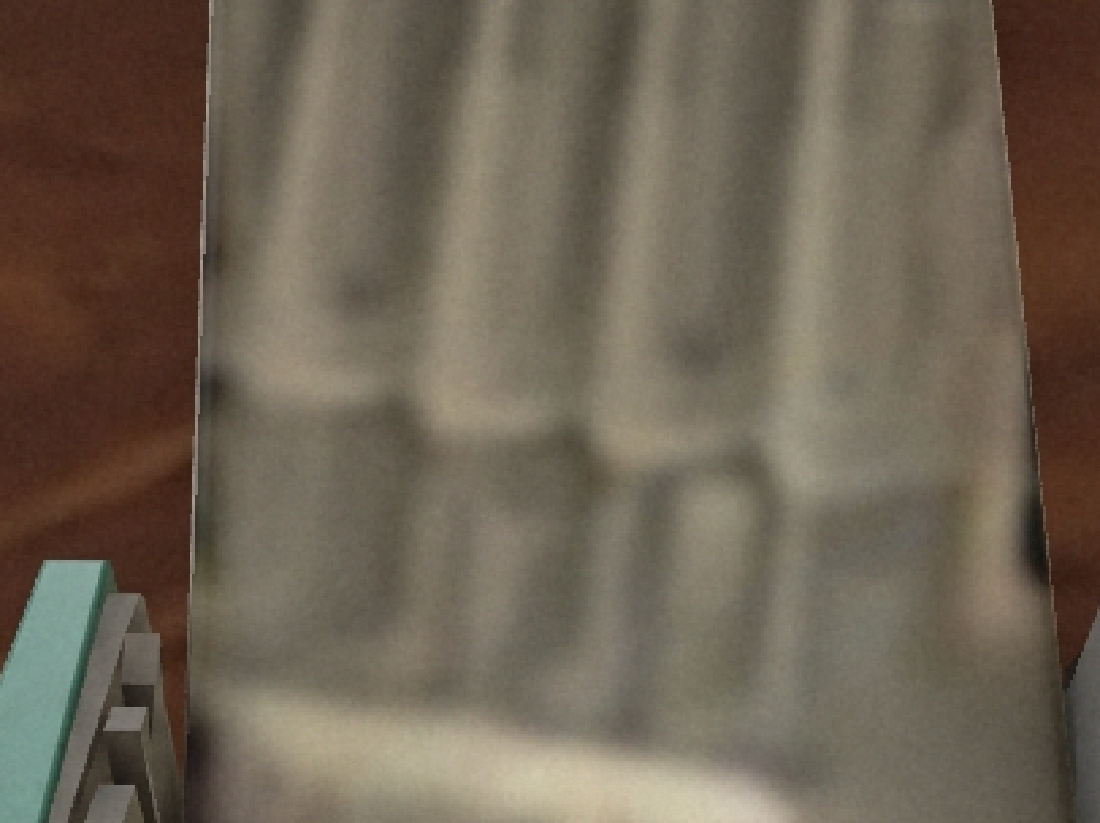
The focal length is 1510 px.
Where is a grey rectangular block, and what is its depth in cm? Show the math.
Location: (554, 242)
Edges: (195, 419), (1037, 448)
Size in pixels = √((1037 − 195)² + (448 − 419)²) = 842 px
Actual size ≈ 5.6 cm
Depth = focal length × actual size / size in pixels = 1510 × 5.6 / 842 = 10.0 cm
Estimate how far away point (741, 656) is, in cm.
9.7
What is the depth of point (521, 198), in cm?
10.4
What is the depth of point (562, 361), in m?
0.102
